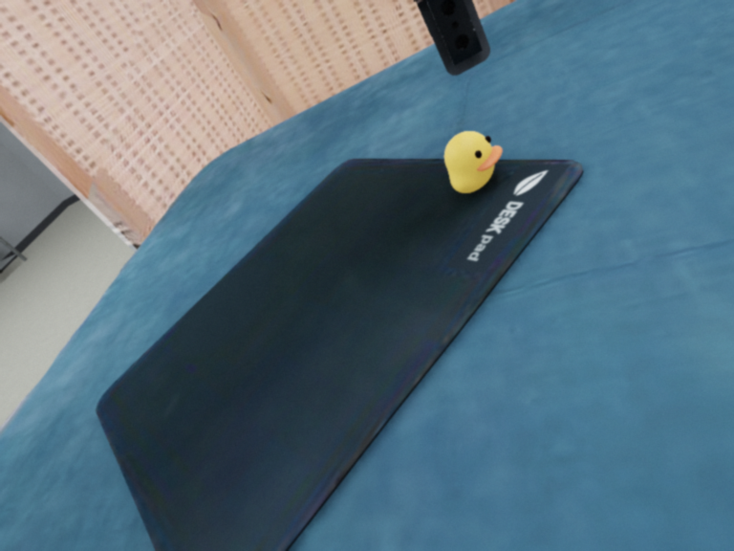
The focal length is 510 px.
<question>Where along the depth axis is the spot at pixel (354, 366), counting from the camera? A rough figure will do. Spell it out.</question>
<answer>Twenty-six centimetres</answer>
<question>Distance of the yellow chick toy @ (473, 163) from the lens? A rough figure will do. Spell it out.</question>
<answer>Thirty-one centimetres</answer>
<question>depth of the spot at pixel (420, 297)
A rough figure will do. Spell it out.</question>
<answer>Twenty-eight centimetres</answer>
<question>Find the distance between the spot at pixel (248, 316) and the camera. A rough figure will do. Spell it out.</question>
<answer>Thirty-six centimetres</answer>
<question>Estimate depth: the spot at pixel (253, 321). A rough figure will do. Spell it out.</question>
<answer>Thirty-five centimetres</answer>
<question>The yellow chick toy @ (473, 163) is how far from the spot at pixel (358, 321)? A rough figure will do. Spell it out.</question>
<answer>Twelve centimetres</answer>
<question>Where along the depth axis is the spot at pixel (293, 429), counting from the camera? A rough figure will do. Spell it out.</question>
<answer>Twenty-five centimetres</answer>
